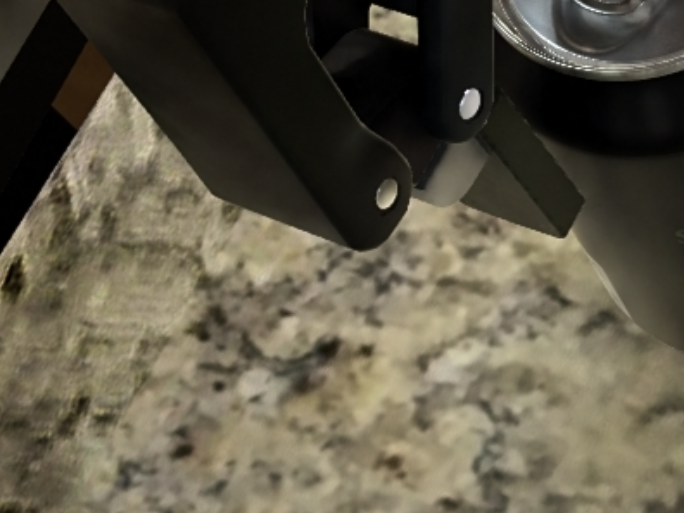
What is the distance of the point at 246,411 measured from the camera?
1.438 feet

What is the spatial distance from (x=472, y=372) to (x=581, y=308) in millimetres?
27

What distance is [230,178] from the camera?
26.7 cm

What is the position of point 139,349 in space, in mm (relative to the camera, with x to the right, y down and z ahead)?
(-45, 21, 454)

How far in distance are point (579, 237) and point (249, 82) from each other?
146mm

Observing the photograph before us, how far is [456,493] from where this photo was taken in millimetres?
415

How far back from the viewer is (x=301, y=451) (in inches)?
16.94

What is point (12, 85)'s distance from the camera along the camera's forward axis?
609mm

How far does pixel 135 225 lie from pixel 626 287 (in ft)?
0.45

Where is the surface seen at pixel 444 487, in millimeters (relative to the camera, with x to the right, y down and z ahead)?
(21, 48, 416)

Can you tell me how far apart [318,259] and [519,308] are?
1.91 inches

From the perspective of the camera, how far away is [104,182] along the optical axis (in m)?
0.47

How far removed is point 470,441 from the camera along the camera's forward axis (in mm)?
418

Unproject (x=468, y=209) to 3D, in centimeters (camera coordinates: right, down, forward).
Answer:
(2.8, -1.0, 43.9)

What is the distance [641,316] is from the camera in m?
0.39

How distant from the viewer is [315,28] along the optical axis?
0.28 metres

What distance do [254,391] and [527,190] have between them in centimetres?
15.6

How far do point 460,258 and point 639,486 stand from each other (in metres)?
0.07
